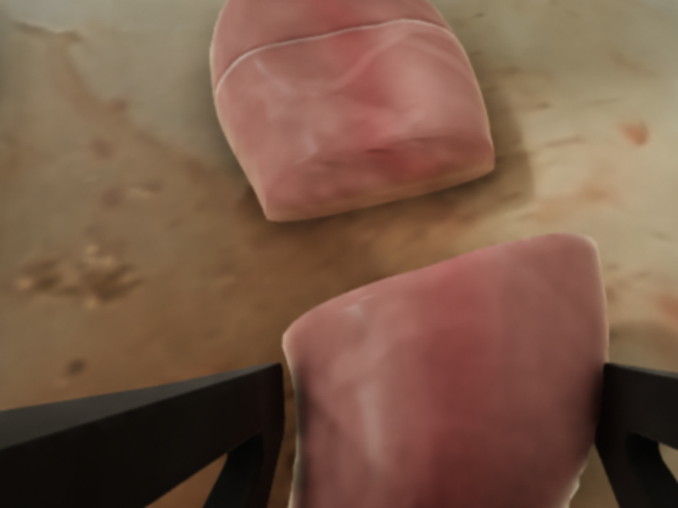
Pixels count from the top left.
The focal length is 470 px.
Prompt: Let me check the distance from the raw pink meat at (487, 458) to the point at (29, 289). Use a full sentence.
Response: The vector from the raw pink meat at (487, 458) to the point at (29, 289) has a length of 14 cm.

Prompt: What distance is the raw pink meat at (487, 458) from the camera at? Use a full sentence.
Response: The raw pink meat at (487, 458) sits 7 cm from the camera.

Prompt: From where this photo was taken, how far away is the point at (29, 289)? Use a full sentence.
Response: The distance between the lens and the point at (29, 289) is 16 cm.

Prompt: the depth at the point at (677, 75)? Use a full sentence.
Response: Measured from the camera, the point at (677, 75) is 16 cm away.

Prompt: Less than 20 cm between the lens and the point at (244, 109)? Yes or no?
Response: yes

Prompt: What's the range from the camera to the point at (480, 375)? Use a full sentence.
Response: Looking through the camera, the point at (480, 375) is about 8 cm away.

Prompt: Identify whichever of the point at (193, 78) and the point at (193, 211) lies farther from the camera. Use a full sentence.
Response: Checking the point at (193, 78) against the point at (193, 211), the farther from the camera turns out to be the point at (193, 78).

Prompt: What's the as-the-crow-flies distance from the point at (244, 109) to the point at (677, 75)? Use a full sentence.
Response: In the real scene, the point at (244, 109) and the point at (677, 75) are separated by 16 cm, point to point.

